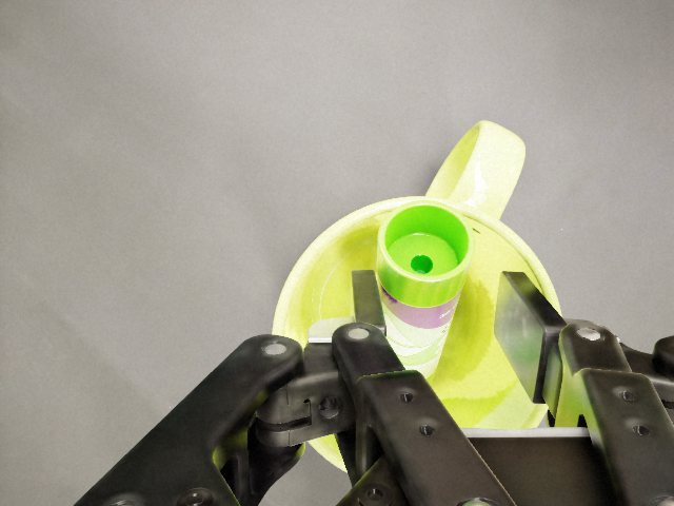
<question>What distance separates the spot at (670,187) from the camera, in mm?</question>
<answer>260</answer>
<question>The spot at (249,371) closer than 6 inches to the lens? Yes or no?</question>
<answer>yes</answer>
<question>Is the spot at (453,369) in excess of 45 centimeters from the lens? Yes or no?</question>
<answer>no</answer>
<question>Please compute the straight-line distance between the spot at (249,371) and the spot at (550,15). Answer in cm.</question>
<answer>23.0</answer>
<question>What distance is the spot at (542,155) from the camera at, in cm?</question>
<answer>25.9</answer>
